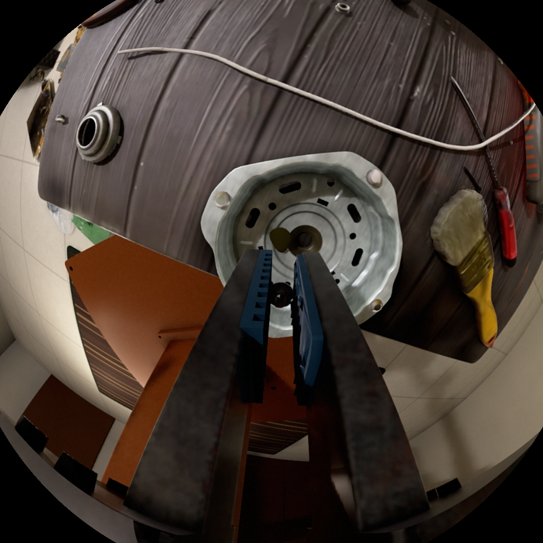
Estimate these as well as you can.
- Which way is the yellow handled brush, left or right of the gripper jaws?
a) left
b) right
- b) right
- Does the hand have to go higher or lower in its camera image to point at the yellow handled brush?
a) up
b) down
- a) up
- How far does the hand need to go straight ahead to be even with the yellow handled brush?
a) 2.3 cm
b) 4.0 cm
- b) 4.0 cm
